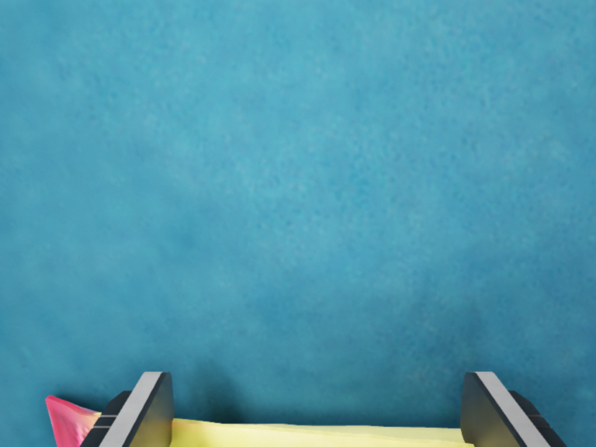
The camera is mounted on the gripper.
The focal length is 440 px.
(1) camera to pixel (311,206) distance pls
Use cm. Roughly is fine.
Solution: roughly 14 centimeters
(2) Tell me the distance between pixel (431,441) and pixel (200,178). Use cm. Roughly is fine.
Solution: roughly 10 centimeters
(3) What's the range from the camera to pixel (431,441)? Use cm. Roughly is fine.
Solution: roughly 12 centimeters
